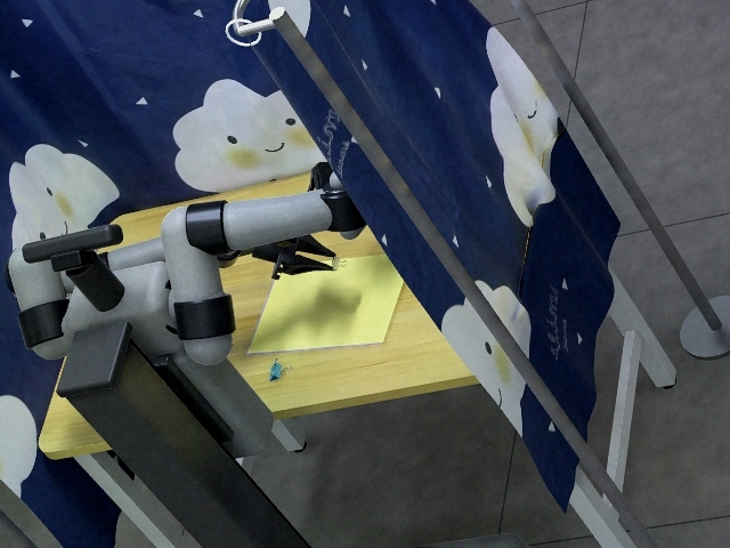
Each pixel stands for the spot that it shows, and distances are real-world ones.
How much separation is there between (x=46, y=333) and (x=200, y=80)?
788 mm

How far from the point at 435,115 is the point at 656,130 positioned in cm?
146.9

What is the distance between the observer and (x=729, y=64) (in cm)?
563.9

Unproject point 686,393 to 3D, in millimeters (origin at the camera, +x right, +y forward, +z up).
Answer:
(652, 5059, -242)

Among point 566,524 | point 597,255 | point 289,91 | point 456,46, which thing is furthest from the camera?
point 566,524

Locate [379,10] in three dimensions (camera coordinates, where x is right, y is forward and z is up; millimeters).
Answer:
(24, 4169, 440)

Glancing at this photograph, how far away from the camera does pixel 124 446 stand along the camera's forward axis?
13.437 ft

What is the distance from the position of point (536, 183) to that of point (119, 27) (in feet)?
2.77

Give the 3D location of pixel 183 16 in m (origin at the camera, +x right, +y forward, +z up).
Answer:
(-0.338, 4.630, 0.478)

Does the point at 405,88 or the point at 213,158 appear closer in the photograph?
the point at 405,88

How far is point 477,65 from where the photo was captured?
4.38 metres

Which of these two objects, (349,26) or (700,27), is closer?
(349,26)

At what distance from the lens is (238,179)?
16.180ft

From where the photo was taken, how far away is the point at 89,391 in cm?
398.3

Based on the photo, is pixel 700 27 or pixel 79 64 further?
pixel 700 27

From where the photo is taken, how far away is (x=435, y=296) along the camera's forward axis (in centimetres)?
406.2

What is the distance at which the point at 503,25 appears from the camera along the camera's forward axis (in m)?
6.13

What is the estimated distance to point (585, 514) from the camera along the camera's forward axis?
15.141 ft

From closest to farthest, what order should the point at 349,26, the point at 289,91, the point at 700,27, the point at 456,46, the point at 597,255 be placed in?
the point at 289,91 < the point at 349,26 < the point at 456,46 < the point at 597,255 < the point at 700,27

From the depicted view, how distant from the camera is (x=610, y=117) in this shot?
225.09 inches

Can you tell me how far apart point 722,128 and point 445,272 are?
62.25 inches

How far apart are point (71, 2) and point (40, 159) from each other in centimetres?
44.8

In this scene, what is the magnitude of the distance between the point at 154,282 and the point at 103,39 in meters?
0.79
